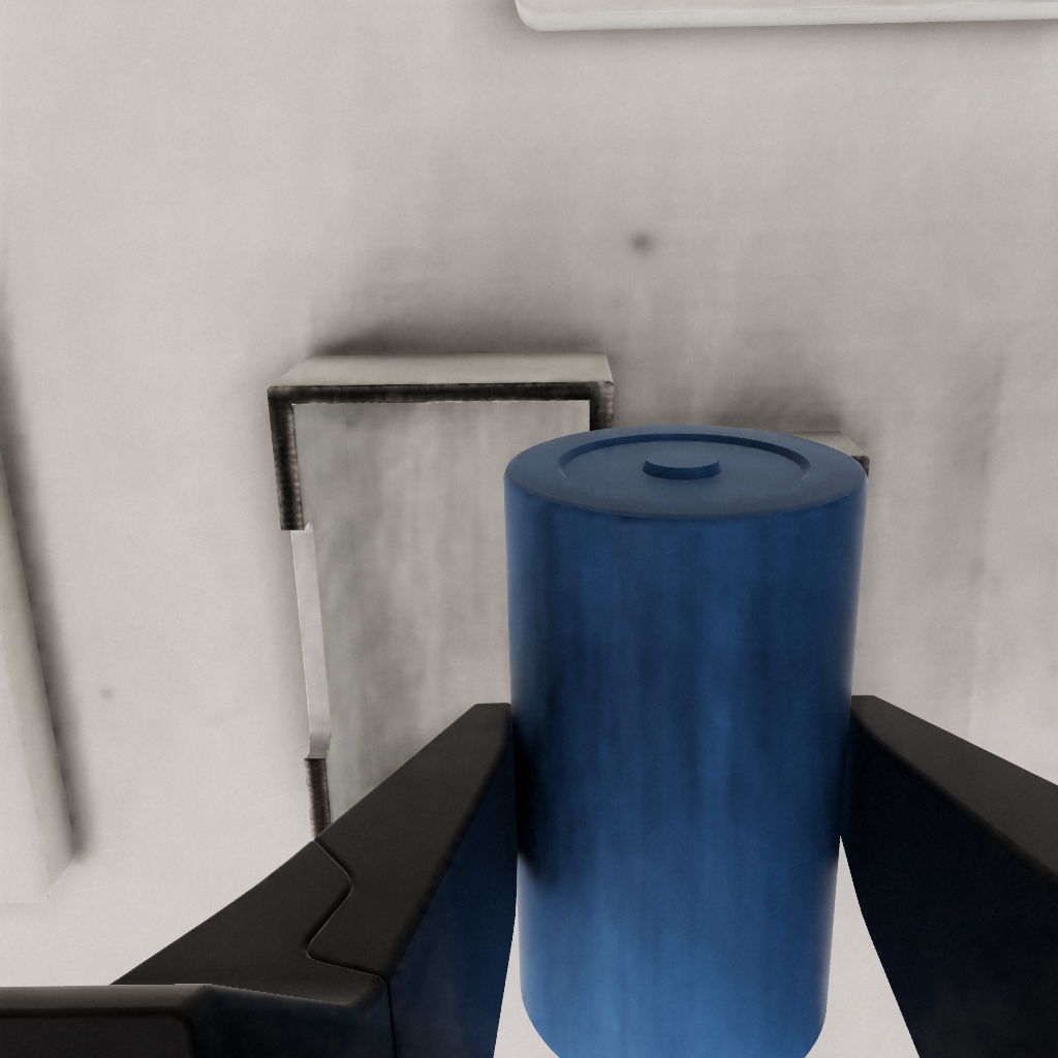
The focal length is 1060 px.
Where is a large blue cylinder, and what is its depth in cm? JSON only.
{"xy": [734, 702], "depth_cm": 8.6}
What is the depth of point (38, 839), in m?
0.156
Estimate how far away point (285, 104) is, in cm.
13.1
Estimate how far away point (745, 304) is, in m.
0.137
